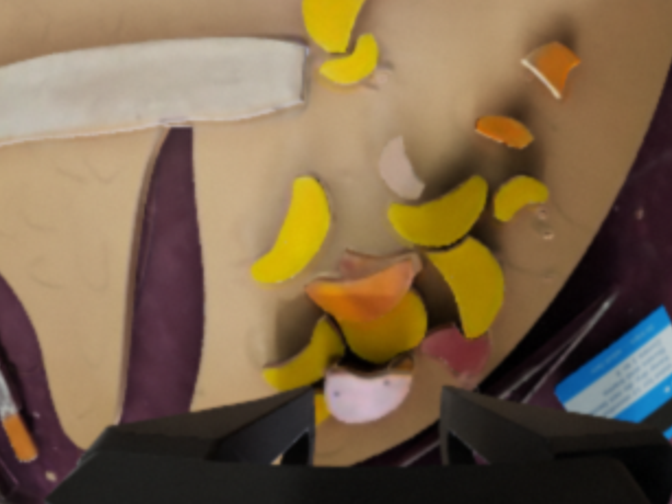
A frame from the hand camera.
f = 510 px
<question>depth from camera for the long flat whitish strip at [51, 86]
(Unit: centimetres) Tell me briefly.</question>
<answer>13.7 cm, roughly.</answer>
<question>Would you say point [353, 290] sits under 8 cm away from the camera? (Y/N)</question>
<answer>N.</answer>
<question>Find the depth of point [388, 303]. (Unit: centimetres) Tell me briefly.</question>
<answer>Close to 14.1 cm.</answer>
